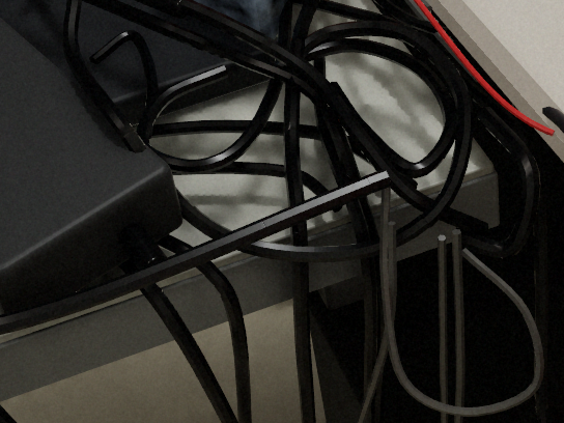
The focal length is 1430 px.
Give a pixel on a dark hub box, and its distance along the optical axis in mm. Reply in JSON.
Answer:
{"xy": [7, 145], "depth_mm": 479}

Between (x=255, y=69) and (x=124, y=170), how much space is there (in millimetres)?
75

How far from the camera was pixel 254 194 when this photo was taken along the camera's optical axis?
50.8 centimetres

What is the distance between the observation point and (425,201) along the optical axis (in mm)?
465

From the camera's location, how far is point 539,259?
49.7 centimetres

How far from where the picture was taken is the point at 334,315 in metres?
1.10

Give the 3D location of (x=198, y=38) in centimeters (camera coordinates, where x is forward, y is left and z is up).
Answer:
(50.8, 3.0, 6.1)

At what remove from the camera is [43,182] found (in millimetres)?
462

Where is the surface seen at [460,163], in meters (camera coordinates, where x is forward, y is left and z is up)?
(0.467, -0.058, 0.016)

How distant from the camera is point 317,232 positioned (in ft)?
1.62

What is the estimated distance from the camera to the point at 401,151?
1.687 feet

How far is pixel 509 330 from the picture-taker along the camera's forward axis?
106.3 cm
